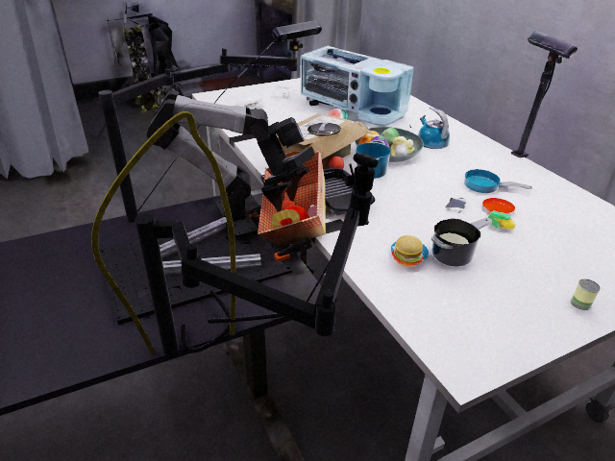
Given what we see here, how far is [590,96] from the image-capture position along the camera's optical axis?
206.0 centimetres

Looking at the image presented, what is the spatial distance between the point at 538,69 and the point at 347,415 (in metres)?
1.689

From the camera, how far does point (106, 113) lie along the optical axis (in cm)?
132.1

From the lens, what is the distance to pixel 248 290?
763 mm

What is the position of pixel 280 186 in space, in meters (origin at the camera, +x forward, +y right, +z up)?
(1.362, -0.074, 0.118)

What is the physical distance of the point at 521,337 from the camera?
1.105m

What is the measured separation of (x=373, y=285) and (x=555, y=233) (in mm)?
589

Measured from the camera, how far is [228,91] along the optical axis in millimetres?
2326

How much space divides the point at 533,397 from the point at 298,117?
141.9 centimetres

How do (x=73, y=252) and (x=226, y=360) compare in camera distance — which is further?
(x=226, y=360)

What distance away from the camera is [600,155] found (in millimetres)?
2093

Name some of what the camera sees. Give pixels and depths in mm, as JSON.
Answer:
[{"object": "teal frying pan", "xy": [477, 182], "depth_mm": 1655}, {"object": "yellow cord", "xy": [221, 182], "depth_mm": 908}, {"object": "blue kettle", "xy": [443, 141], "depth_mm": 1854}, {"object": "toy hamburger", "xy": [403, 247], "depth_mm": 1260}, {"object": "black pan", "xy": [446, 251], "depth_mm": 1270}]

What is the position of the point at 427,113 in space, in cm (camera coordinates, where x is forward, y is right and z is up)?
(214.2, 50.8, 49.6)

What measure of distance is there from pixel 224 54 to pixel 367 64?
644 millimetres

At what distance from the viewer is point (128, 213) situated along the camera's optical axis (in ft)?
4.932

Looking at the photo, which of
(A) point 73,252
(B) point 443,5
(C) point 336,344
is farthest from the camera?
(B) point 443,5

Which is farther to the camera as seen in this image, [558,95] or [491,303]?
[558,95]

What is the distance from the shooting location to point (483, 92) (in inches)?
100.64
